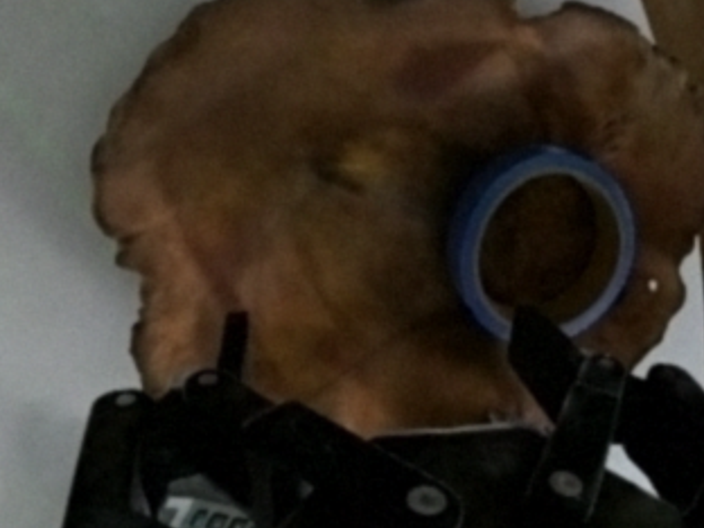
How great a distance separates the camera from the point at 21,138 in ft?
0.594

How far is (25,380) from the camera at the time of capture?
211 mm

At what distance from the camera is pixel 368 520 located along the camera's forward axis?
72 mm

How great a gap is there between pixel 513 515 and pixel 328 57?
165 millimetres

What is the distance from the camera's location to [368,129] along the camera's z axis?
8.50 inches

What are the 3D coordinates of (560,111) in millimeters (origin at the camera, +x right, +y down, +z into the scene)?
(98, -75, 229)

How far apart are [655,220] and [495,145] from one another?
105mm

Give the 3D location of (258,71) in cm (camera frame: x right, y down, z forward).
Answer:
(-3.1, -6.9, 17.5)

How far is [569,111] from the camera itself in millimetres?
229

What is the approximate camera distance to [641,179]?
24.7cm

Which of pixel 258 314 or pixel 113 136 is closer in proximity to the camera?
pixel 113 136

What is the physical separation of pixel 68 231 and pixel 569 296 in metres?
0.249

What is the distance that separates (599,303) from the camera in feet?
0.815

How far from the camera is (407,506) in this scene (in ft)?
0.229

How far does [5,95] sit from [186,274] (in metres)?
0.109

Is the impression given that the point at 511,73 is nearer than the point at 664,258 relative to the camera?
Yes

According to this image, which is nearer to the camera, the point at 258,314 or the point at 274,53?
the point at 274,53
